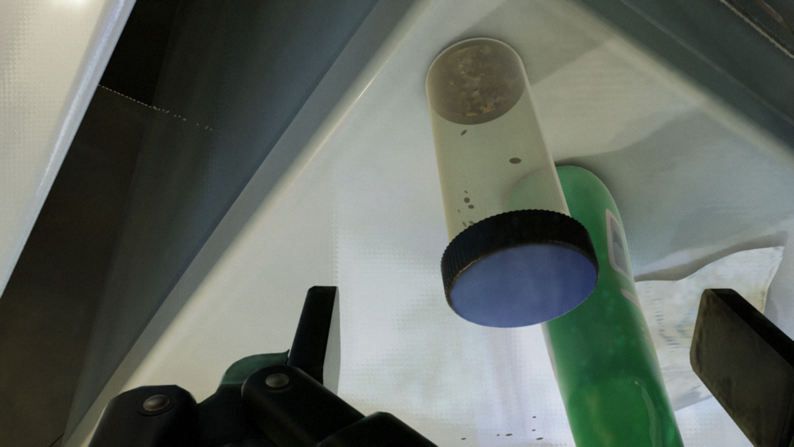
The lateral correction needed for the spot at pixel (763,104) is to the right.
The fingertips would draw even with the spot at pixel (754,249) after a forward move of 191 mm.
Counting only the direction the gripper points, the spot at pixel (763,104) is ahead of the jaw tips by 193 mm.
